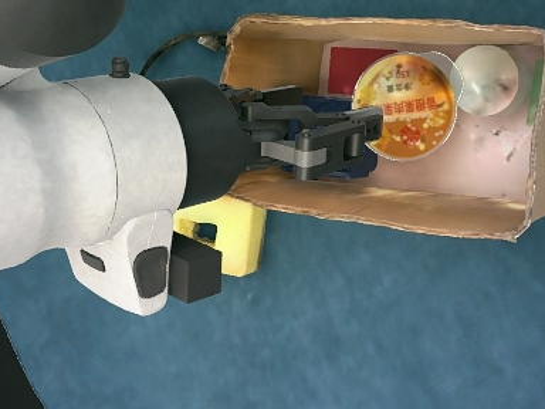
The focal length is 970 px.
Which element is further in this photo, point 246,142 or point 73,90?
point 246,142

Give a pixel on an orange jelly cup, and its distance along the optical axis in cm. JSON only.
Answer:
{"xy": [402, 93], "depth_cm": 75.6}

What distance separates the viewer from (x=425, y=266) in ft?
2.698

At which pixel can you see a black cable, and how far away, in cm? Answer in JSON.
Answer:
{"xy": [213, 44], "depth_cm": 89.8}

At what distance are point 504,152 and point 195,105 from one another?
13.16 inches

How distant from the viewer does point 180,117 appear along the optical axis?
0.521m

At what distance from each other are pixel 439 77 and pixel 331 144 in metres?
0.220

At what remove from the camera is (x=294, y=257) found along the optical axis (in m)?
0.882

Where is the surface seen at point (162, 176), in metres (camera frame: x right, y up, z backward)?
(-0.057, 0.014, -0.502)

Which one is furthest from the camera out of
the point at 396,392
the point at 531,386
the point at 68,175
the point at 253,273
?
the point at 253,273

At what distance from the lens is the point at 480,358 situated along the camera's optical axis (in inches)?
31.70

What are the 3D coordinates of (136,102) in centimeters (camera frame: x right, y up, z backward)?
(-7.0, 5.2, -50.0)

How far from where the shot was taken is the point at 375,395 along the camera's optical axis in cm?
85.3

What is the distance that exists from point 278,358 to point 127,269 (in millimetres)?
402

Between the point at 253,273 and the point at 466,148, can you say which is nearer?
the point at 466,148

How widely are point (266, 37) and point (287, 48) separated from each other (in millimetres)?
40

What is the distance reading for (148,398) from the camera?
3.192 ft

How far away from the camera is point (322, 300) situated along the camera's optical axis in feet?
2.858

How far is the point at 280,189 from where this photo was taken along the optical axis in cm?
75.3
